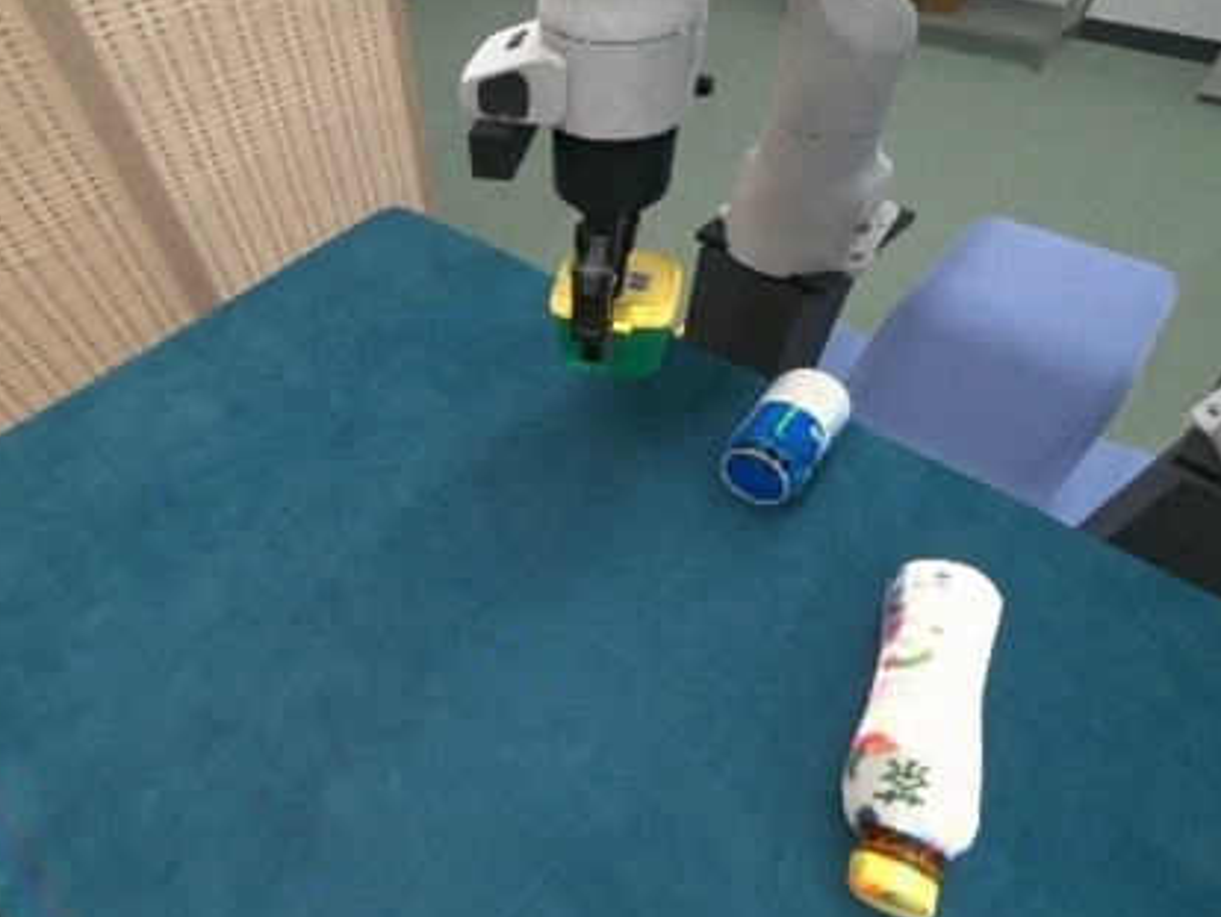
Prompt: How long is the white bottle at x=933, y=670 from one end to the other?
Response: Roughly 192 millimetres.

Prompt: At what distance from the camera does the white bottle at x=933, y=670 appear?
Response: Roughly 388 millimetres from the viewpoint.

